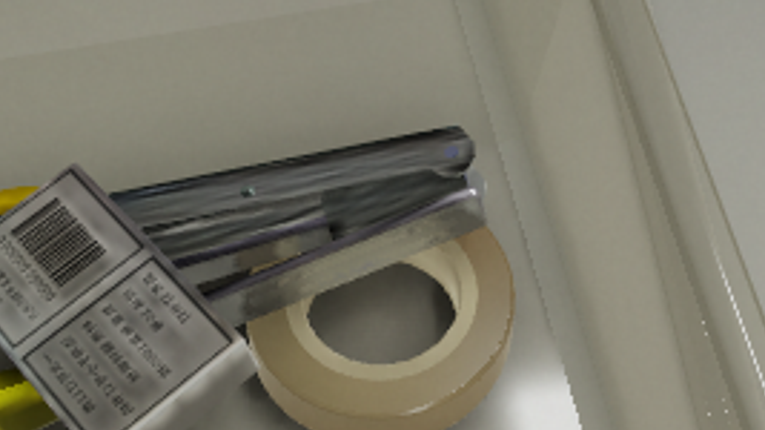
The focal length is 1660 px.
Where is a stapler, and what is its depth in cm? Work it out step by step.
Position in the image: (353, 230)
Endpoints: (291, 157), (318, 292)
Size in pixels = sqrt((318 - 291)^2 + (292 - 157)^2) = 138 px
Physical size: about 2.5 cm
Depth = focal length * physical size / size in pixels = 1660 * 2.5 / 138 = 30.1 cm
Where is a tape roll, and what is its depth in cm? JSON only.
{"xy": [434, 382], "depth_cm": 29.1}
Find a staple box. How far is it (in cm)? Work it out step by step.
Position in the image: (167, 362)
Endpoints: (26, 376), (168, 258)
Size in pixels = sqrt((168 - 26)^2 + (376 - 258)^2) = 185 px
Physical size: about 2.9 cm
Depth = focal length * physical size / size in pixels = 1660 * 2.9 / 185 = 26.0 cm
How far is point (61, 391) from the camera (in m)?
0.263
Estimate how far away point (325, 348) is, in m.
0.292
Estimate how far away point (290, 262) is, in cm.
28.6
